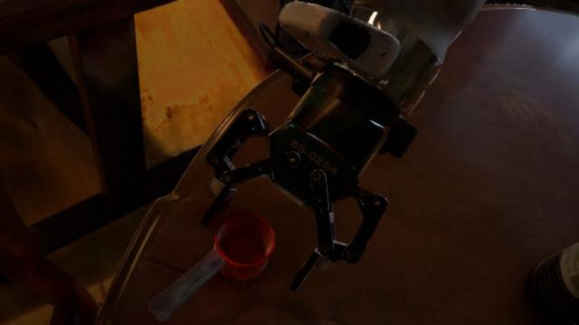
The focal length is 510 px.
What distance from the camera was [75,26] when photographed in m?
0.66

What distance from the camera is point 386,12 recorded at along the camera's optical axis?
381mm

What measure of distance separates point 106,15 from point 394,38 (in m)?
0.45

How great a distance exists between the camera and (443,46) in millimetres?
397

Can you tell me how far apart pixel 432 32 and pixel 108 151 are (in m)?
0.70

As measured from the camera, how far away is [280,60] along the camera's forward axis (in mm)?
512

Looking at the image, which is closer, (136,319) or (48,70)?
(136,319)

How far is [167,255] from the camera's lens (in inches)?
17.85

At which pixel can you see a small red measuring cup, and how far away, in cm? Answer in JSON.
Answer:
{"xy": [235, 251], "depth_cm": 46.4}

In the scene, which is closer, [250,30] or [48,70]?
[48,70]

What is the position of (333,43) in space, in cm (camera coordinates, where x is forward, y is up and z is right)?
(35.9, 8.3, 3.1)

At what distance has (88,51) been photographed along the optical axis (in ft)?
2.34

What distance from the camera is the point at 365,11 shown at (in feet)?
1.29

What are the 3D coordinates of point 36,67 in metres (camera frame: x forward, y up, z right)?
(1.286, 0.239, -0.633)

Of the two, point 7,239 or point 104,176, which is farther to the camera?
point 104,176

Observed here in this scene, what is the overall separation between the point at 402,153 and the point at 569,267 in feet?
0.57

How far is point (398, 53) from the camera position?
378mm

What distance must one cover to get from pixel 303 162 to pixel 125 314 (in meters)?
0.19
